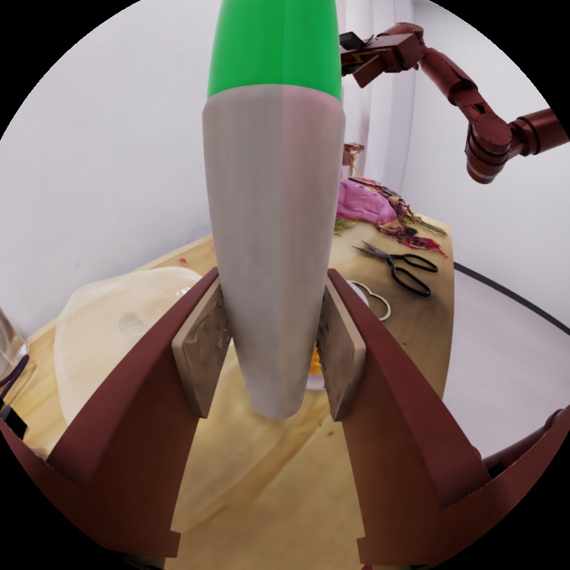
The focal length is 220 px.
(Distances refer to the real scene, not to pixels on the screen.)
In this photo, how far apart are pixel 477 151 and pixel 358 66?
22.6 cm

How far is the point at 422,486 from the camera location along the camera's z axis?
0.012m

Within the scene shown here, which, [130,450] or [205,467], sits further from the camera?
[205,467]

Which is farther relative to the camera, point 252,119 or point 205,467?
point 205,467

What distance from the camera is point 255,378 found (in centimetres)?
6.5

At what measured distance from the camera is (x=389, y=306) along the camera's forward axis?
0.230 metres

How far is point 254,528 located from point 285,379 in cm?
11.6

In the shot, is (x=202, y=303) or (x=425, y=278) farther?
(x=425, y=278)

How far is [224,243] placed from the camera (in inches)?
1.53

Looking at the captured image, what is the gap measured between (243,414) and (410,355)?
158 millimetres

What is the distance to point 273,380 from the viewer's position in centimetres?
6.3

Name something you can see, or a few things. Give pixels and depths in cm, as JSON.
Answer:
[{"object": "green capped bottle", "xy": [268, 249], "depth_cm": 3.6}, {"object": "black scissors", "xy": [388, 260], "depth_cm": 30.3}, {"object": "red fan pendant", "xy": [364, 181], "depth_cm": 45.3}]

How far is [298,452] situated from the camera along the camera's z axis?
11.6 centimetres

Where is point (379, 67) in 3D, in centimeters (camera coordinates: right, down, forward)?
(12.4, -28.5, 16.7)

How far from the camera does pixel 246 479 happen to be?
0.323ft

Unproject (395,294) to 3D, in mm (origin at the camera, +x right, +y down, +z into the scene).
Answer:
(138, 12, 252)

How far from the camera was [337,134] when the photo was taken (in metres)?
0.028

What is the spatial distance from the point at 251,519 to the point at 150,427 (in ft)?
0.428
